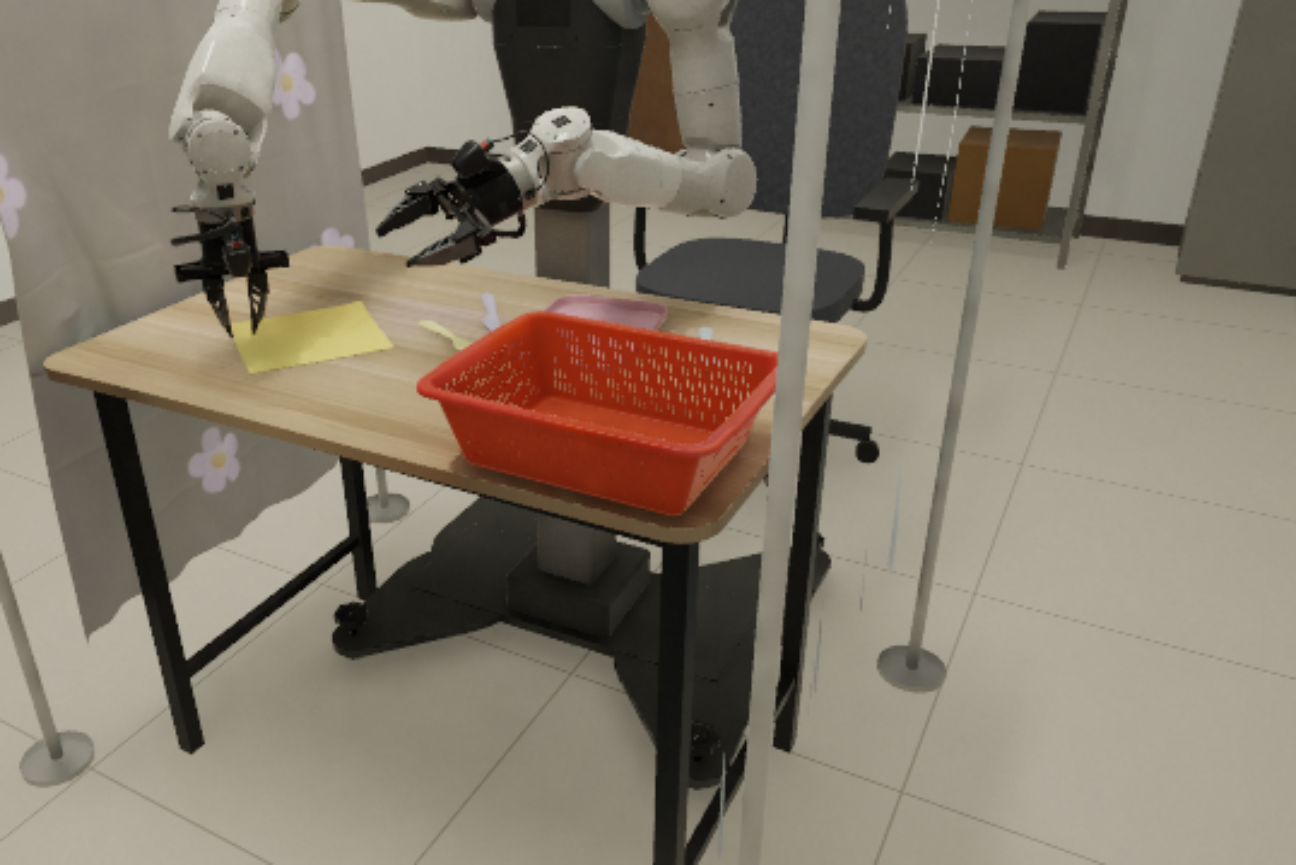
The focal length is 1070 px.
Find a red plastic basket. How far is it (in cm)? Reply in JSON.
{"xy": [504, 434], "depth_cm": 112.5}
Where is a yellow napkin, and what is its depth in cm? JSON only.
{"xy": [355, 324], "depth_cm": 157.7}
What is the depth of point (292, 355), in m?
1.481
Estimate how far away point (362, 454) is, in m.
1.238
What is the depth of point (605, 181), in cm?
138.7
